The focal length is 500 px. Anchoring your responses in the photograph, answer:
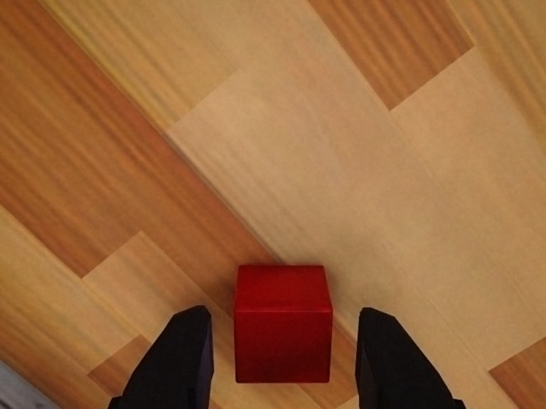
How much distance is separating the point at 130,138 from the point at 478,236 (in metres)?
0.123

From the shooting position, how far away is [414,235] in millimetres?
175

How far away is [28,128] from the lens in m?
0.161

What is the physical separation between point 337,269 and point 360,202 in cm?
2.6

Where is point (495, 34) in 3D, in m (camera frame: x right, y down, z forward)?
(0.067, -0.051, 0.152)

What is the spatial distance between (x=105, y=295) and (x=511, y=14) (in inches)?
6.42

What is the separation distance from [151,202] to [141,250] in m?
0.019

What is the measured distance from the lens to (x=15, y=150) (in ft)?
0.538

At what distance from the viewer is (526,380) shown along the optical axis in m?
0.198

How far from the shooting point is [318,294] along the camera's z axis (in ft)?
0.524

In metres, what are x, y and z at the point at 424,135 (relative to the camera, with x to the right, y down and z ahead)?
(0.049, -0.022, 0.163)

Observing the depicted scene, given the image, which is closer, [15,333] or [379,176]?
[379,176]

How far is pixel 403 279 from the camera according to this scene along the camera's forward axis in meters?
0.181

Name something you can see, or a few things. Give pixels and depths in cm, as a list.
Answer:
- red cube (264, 322): 15.4 cm

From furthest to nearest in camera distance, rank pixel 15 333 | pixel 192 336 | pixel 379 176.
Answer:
pixel 15 333
pixel 379 176
pixel 192 336

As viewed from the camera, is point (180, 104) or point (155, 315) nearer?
point (180, 104)

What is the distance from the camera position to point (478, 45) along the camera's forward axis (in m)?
0.153

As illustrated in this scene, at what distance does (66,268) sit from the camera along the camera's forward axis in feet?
0.589
